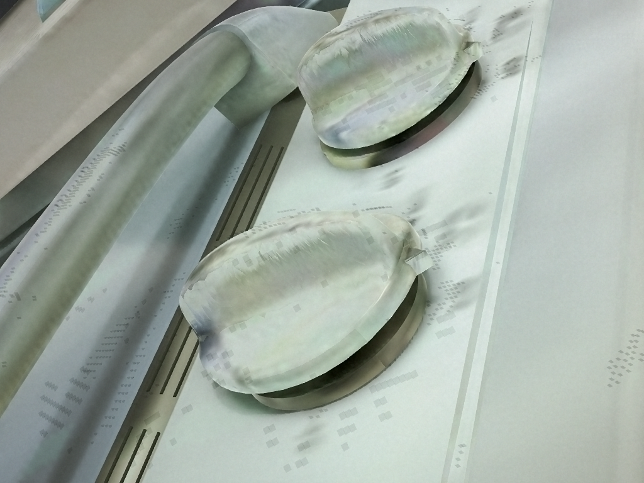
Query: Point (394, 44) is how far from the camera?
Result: Around 0.300 metres.
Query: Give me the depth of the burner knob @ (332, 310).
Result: Depth: 0.236 metres.
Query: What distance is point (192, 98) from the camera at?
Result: Maybe 0.351 metres.
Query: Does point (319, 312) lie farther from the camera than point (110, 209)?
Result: No.
